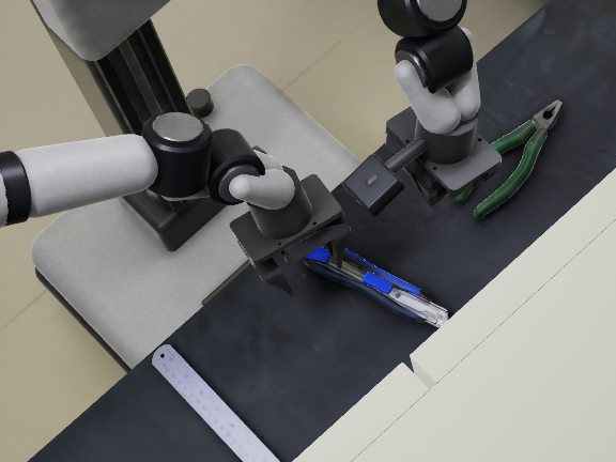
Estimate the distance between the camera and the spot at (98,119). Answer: 2.22 meters.
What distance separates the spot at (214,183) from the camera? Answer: 1.48 meters.
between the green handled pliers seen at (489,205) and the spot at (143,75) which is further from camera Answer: The spot at (143,75).
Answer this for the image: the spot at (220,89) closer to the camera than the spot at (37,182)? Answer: No.
